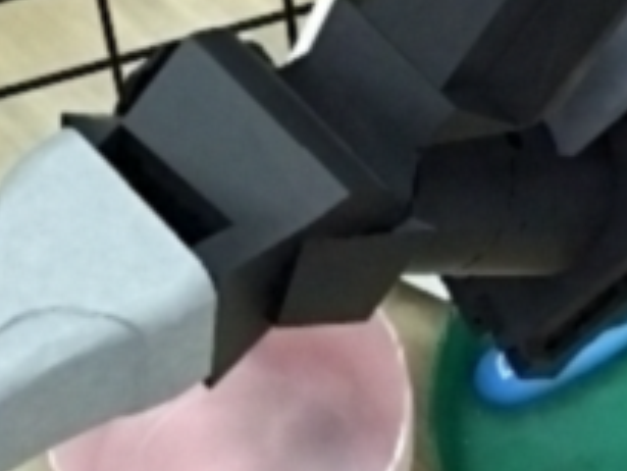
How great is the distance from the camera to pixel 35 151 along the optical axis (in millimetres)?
928

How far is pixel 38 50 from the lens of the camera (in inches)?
53.47

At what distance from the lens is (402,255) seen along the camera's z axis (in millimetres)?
962

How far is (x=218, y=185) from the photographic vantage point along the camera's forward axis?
92.7 centimetres

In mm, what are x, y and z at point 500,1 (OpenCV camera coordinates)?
(50, -62, 946)

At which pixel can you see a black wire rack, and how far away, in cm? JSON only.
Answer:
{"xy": [32, 84], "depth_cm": 129.2}

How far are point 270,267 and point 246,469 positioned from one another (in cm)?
34.4

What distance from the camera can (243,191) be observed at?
0.927 metres

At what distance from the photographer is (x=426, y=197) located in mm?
987

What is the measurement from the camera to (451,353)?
127.1 centimetres

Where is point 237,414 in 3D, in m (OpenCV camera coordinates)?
(-0.028, 0.065, 1.276)

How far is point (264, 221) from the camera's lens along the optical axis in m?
0.922
